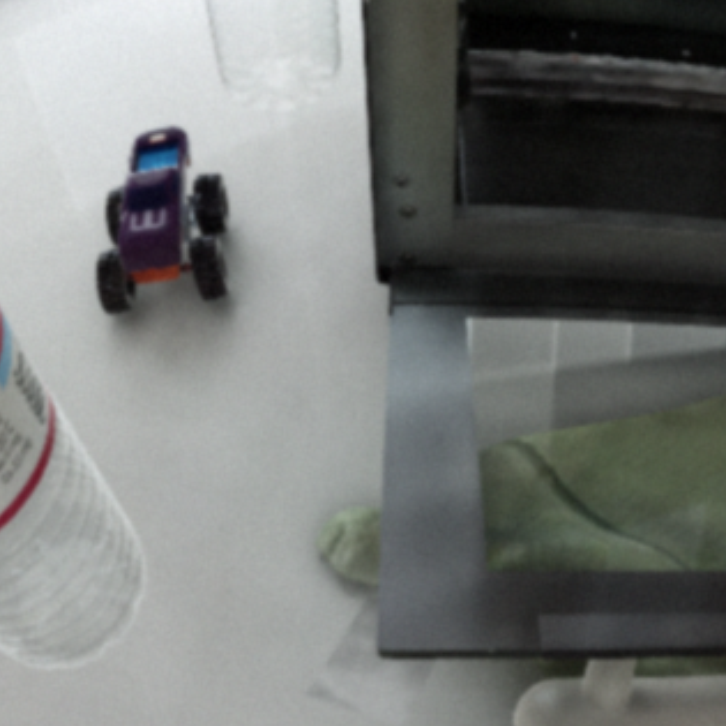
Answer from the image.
Determine whether the toy monster truck at pixel [150, 254] or the mini oven at pixel [720, 127] is closer to the camera.
Answer: The toy monster truck.
Distance to pixel [121, 457] exceeds distance to pixel [280, 678] by how much? Round it.
Answer: 2 inches.
What distance separates the mini oven at pixel [720, 127] from the toy monster truck at pixel [150, 254]? Round it.
Answer: 11 inches.
If you measured from the camera, how much farther would pixel [95, 49] be than pixel [674, 609]? Round it.
Answer: 12 inches.
Where along the depth axis is pixel [21, 489], counting from the camera? Round it.
Answer: 8 inches.
Camera distance of pixel [180, 300]? Round it.
Answer: 15 inches.
Work out how far pixel [312, 713] is from the camera's viewpoint. Round it.
Answer: 10 inches.
